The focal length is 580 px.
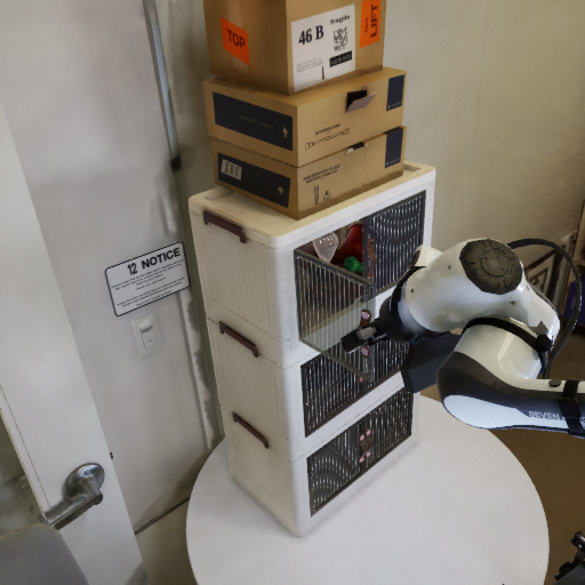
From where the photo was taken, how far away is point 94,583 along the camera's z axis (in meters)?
1.419

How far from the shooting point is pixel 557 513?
2.283 metres

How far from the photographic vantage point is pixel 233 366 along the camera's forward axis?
1324 mm

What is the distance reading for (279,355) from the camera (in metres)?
1.149

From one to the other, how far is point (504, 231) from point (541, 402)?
205.4 centimetres

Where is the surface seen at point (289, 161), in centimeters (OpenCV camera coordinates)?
(-0.5, -23.6, 104.4)

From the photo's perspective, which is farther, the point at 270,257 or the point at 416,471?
the point at 416,471

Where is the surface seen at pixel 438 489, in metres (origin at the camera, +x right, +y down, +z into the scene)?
(0.386, 0.522, 1.530)

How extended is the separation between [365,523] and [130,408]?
0.662 meters

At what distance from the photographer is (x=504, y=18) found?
1.959 metres

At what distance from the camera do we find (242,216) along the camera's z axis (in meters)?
1.096

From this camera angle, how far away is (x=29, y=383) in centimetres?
111.8

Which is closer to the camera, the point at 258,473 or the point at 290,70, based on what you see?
the point at 290,70

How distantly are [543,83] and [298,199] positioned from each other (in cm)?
168.3

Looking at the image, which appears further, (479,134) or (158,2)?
(479,134)

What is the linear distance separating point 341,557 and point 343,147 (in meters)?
0.948

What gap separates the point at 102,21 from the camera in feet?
3.643
